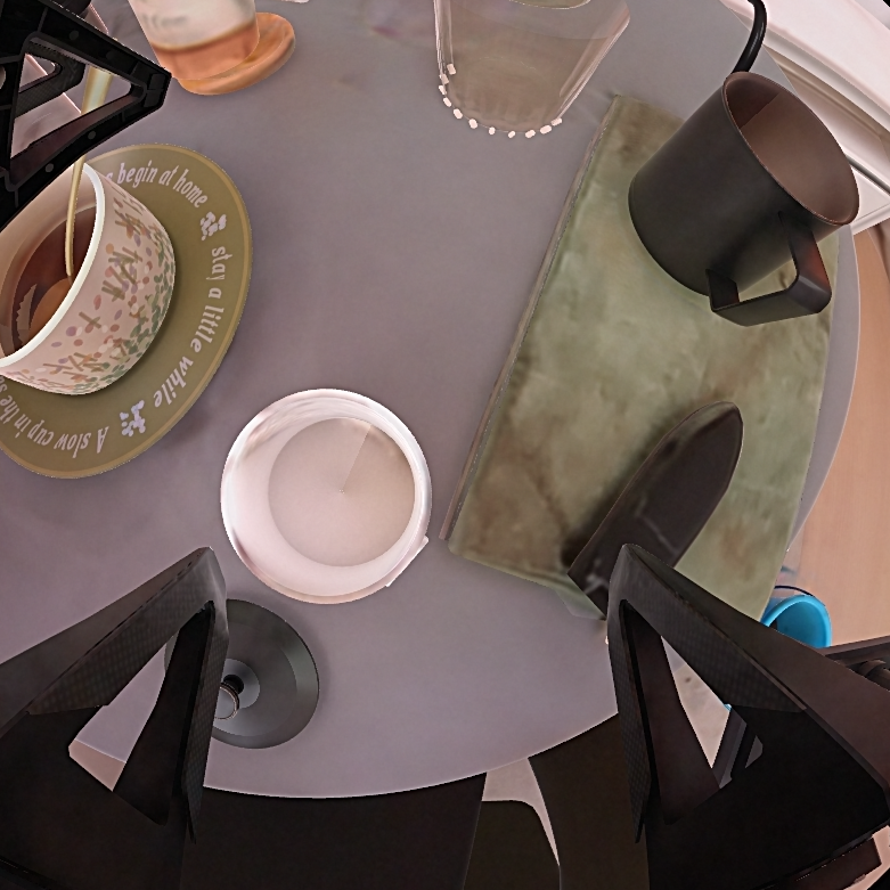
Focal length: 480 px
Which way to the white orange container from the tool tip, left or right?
left
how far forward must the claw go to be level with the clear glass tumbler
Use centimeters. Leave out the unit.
19.3
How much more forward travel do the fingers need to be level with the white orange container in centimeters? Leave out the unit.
16.4
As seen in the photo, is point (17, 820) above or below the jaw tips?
Below
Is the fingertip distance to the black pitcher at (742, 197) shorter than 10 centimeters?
No
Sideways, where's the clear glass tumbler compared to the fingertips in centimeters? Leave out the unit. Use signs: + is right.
4.4
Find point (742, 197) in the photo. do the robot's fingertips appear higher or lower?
Lower
